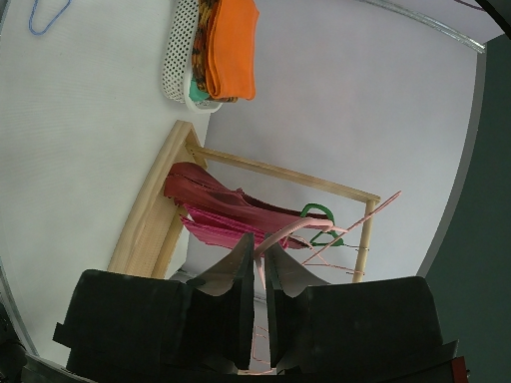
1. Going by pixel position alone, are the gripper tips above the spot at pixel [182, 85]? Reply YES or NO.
NO
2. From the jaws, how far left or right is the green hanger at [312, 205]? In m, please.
Right by 0.094 meters
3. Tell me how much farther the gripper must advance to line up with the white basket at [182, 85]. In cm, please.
39.8 centimeters
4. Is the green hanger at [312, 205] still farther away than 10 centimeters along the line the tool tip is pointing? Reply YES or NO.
YES
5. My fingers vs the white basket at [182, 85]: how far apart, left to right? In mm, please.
Left by 159 millimeters
